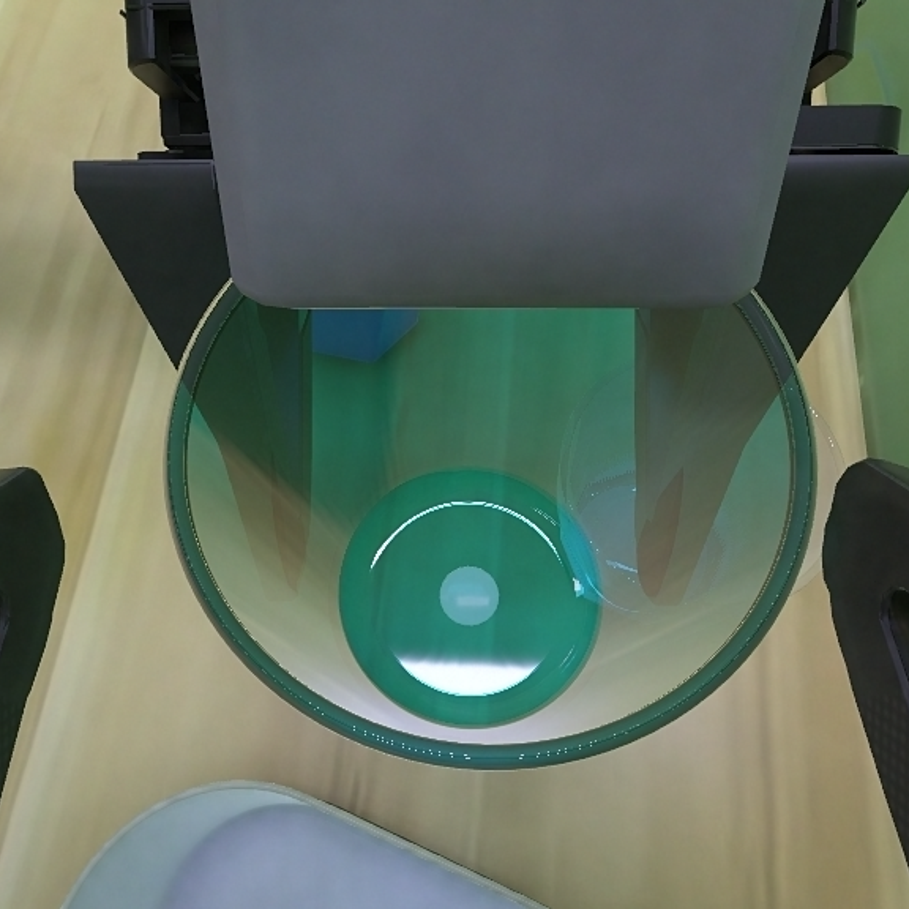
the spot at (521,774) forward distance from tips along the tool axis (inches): 3.2
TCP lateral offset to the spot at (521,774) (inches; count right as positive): 1.4
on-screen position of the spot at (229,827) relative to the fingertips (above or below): below
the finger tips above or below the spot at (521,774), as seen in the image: above
